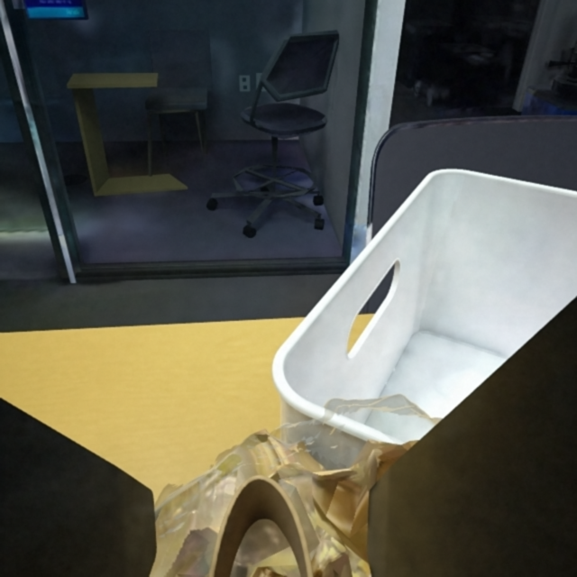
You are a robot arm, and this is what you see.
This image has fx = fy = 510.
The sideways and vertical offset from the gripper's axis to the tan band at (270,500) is 1 millimetre right and 15 millimetres down.
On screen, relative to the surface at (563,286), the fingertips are lower.
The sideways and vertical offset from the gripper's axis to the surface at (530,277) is 203 millimetres right and 24 millimetres down.
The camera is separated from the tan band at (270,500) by 109 millimetres.
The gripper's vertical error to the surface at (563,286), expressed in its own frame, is 29 millimetres down.
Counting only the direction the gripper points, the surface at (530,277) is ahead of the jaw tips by 337 millimetres.
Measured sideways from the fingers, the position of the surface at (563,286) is 224 millimetres right.
